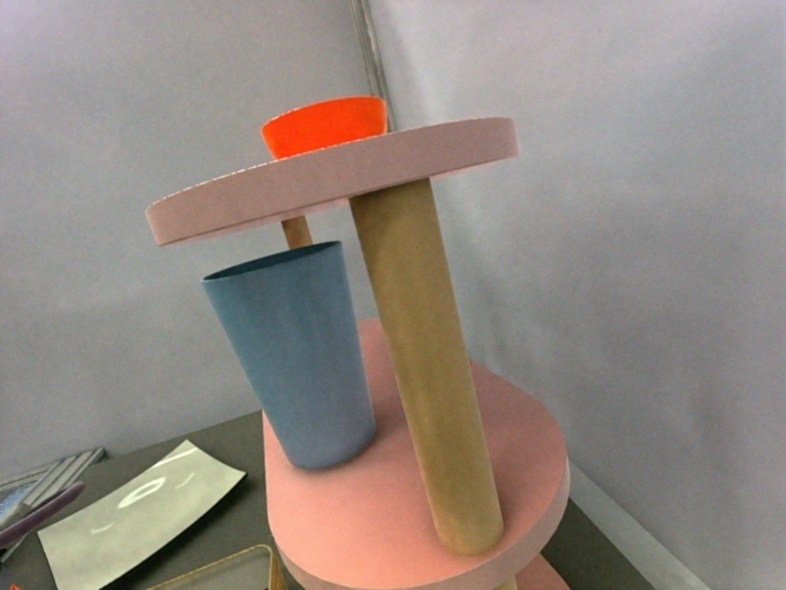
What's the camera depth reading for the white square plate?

Close to 54.0 centimetres.

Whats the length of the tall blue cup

It's 14.7 centimetres long.

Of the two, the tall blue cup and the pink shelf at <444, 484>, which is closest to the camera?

Going with the pink shelf.

